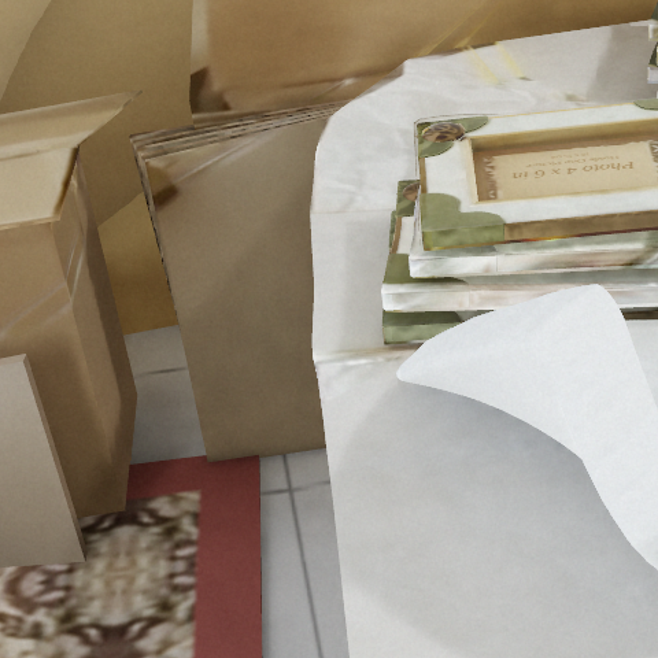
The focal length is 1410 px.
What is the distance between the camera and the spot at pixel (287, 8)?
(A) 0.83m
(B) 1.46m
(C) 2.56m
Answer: (B) 1.46m
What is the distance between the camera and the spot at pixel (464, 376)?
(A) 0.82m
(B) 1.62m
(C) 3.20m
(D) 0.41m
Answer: (A) 0.82m
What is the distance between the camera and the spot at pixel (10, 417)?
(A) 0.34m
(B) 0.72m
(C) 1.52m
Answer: (C) 1.52m
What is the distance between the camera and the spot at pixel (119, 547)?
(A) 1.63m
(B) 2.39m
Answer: (A) 1.63m
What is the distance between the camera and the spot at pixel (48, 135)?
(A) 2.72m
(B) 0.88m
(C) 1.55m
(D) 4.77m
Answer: (C) 1.55m
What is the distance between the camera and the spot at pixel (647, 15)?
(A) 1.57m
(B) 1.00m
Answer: (A) 1.57m
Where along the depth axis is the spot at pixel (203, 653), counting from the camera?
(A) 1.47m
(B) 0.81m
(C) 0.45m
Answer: (A) 1.47m
